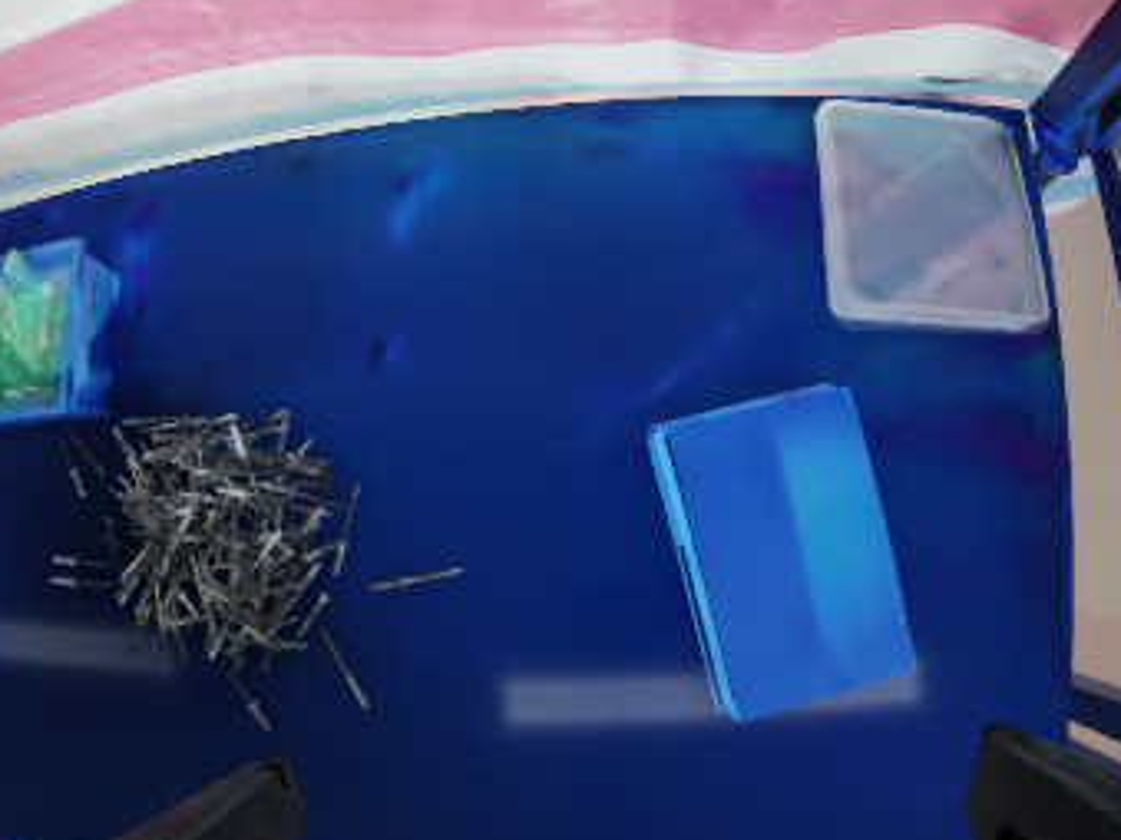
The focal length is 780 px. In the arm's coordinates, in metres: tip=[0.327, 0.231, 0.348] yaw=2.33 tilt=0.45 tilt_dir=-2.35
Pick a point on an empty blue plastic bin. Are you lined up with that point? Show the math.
Empty blue plastic bin: at (785, 613)
Going straight down, the gripper lands at: (631, 592)
Offset right in the image ≈ 0.067 m
Offset up in the image ≈ -0.008 m
Image right, in the arm's axes = (cos(yaw), sin(yaw)) = (cos(2.33), sin(2.33)) = (-0.688, 0.725)
Image up, in the arm's axes = (-sin(yaw), cos(yaw)) = (-0.725, -0.688)
Move = offset right × image right + offset up × image up = 0.067 × (-0.688, 0.725) + (-0.008) × (-0.725, -0.688) = (-0.040, 0.054) m
Target = tip + move = (0.327, 0.231) + (-0.040, 0.054) = (0.287, 0.285) m
Length of the move = √((-0.040)² + 0.054²) = 0.067 m
Lined up (within 0.02 m)? 0.067 ≥ 0.02, so no
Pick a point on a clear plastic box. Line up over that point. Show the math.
Clear plastic box: at (973, 262)
Going straight down, the gripper lands at: (631, 592)
Offset right in the image ≈ 0.192 m
Offset up in the image ≈ 0.163 m
Image right, in the arm's axes = (cos(yaw), sin(yaw)) = (cos(2.33), sin(2.33)) = (-0.688, 0.725)
Image up, in the arm's axes = (-sin(yaw), cos(yaw)) = (-0.725, -0.688)
Move = offset right × image right + offset up × image up = 0.192 × (-0.688, 0.725) + 0.163 × (-0.725, -0.688) = (-0.250, 0.027) m
Target = tip + move = (0.327, 0.231) + (-0.250, 0.027) = (0.077, 0.258) m
Length of the move = √((-0.250)² + 0.027²) = 0.251 m
Lined up before the move (within 0.02 m)? 0.251 ≥ 0.02, so no
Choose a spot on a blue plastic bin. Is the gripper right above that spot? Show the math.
Blue plastic bin: at (94, 372)
Going straight down, the gripper lands at: (631, 592)
Offset right in the image ≈ -0.295 m
Offset up in the image ≈ 0.124 m
Image right, in the arm's axes = (cos(yaw), sin(yaw)) = (cos(2.33), sin(2.33)) = (-0.688, 0.725)
Image up, in the arm's axes = (-sin(yaw), cos(yaw)) = (-0.725, -0.688)
Move = offset right × image right + offset up × image up = -0.295 × (-0.688, 0.725) + 0.124 × (-0.725, -0.688) = (0.113, -0.299) m
Target = tip + move = (0.327, 0.231) + (0.113, -0.299) = (0.440, -0.068) m
Length of the move = √(0.113² + (-0.299)²) = 0.320 m
Lined up (within 0.02 m)? 0.320 ≥ 0.02, so no
